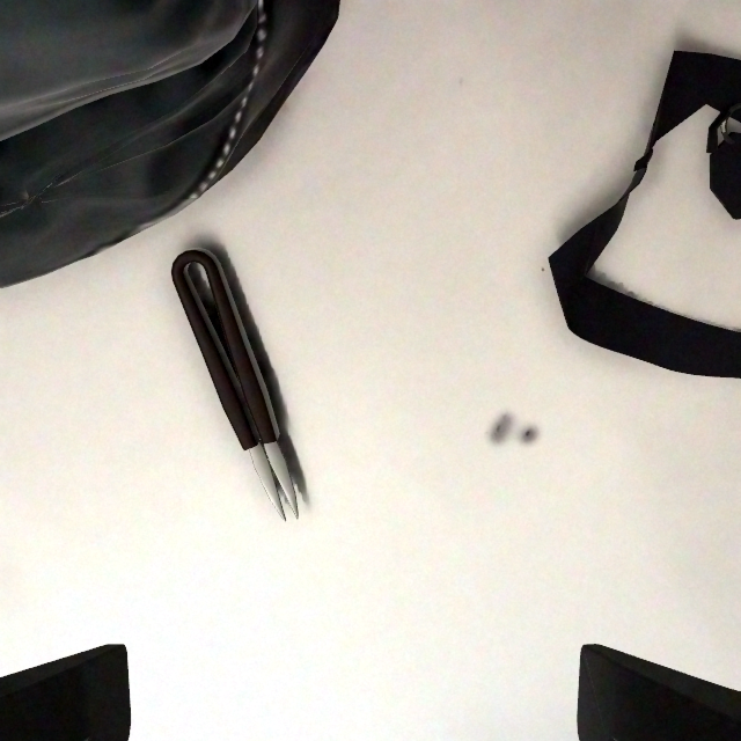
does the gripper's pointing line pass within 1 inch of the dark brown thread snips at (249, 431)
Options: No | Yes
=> No
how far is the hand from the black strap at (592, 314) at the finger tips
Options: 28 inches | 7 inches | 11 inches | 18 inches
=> 7 inches
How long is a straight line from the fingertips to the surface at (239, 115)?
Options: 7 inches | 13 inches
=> 7 inches
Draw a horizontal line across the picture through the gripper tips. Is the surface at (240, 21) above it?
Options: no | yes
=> yes
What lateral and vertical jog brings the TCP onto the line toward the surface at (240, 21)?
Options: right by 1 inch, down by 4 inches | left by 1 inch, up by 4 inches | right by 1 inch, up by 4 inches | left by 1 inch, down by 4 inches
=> left by 1 inch, up by 4 inches
